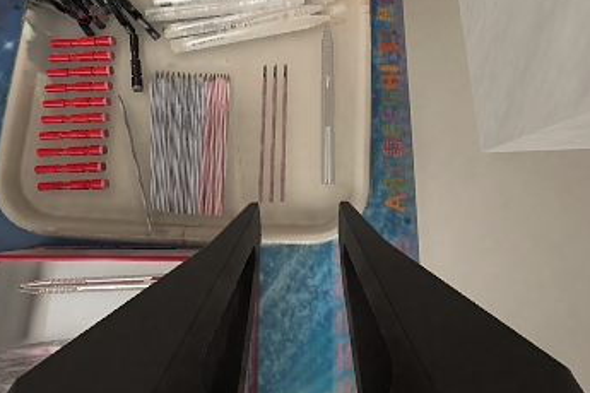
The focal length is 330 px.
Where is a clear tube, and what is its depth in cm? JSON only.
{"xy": [325, 65], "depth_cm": 24.9}
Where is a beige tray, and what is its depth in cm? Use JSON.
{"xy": [69, 216], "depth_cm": 22.6}
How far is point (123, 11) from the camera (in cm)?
26.7
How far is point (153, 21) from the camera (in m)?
0.263
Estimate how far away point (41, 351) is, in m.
0.208
